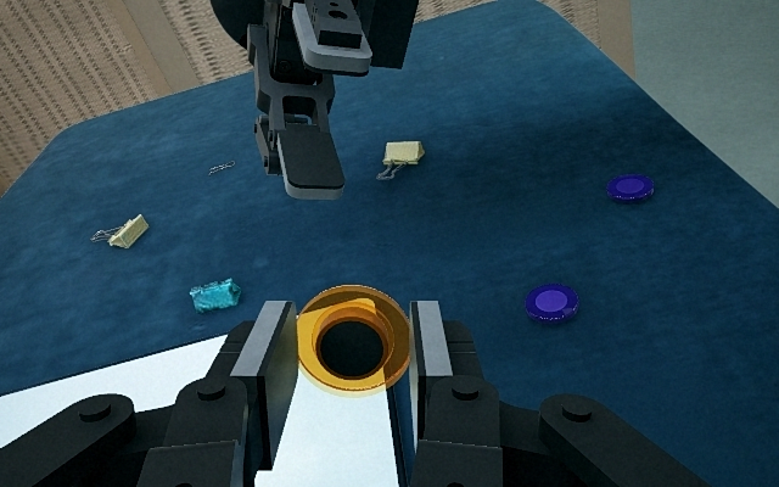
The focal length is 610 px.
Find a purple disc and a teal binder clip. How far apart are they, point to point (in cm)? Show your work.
Purple disc: at (547, 308), depth ≈ 34.6 cm
Teal binder clip: at (213, 301), depth ≈ 43.6 cm
Gap across the image ≈ 21.6 cm
Depth gap = 43.6 − 34.6 = 9.0 cm
Distance = √(gap across the image² + depth gap²) = √(21.6² + 9.0²) = 23.4 cm
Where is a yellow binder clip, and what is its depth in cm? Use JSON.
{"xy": [404, 155], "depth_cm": 53.6}
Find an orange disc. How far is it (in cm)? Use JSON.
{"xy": [374, 332], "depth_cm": 14.8}
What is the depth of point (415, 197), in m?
0.489
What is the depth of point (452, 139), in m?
0.552
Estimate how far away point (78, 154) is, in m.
0.786
